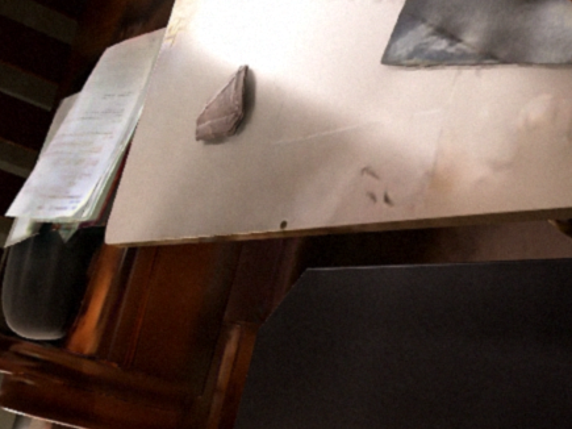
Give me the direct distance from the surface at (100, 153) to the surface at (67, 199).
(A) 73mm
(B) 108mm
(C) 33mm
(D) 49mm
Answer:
A
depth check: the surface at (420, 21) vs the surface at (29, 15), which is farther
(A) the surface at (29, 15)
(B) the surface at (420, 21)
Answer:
A
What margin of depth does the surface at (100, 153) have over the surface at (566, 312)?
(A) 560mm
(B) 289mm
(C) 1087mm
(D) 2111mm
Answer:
A
